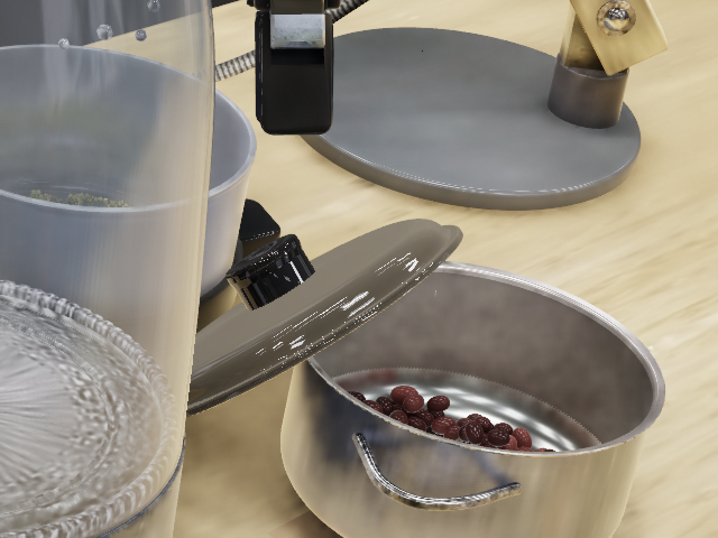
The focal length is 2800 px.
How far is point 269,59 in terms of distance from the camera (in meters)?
0.874

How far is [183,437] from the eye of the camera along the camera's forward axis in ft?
2.815

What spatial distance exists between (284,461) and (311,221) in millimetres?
193

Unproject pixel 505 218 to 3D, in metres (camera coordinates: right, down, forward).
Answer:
(0.057, -0.020, 1.099)

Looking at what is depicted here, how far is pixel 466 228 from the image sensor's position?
1087 millimetres

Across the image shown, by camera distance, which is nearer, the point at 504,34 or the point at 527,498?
the point at 527,498

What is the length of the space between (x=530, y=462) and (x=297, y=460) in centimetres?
8.0

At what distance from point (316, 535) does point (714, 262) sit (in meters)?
0.266

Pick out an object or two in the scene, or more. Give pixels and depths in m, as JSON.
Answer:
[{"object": "desk lamp", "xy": [557, 141], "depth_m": 1.141}, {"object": "dark lid", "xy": [244, 351], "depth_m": 0.871}, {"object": "red bean", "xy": [490, 439], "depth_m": 0.937}]

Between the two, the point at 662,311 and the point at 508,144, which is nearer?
the point at 662,311

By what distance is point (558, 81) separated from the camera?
1157 mm

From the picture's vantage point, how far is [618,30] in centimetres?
112.3

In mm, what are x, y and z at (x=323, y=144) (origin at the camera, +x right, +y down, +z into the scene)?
(-14, -50, 1117)

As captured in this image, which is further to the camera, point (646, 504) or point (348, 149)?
point (348, 149)

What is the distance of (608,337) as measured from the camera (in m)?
0.930

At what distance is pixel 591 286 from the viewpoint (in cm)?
106.2

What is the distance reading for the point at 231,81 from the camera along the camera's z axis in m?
1.167

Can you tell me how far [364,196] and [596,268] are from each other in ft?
0.314
